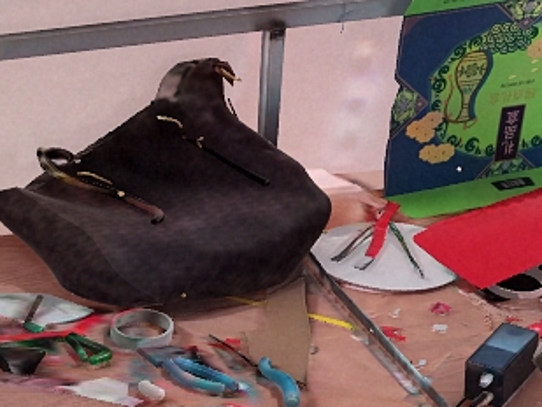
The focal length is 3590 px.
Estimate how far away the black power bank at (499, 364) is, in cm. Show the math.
True span ≈ 7.1 cm
Endpoints: (480, 345), (520, 385)
Apparent span = sqrt((520 - 480)^2 + (385 - 345)^2) = 57 px
Distance = focal length * true span / apparent span = 3590 * 7.1 / 57 = 447.2 cm
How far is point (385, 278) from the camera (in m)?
4.61
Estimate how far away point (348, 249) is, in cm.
466.7
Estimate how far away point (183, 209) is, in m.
4.59
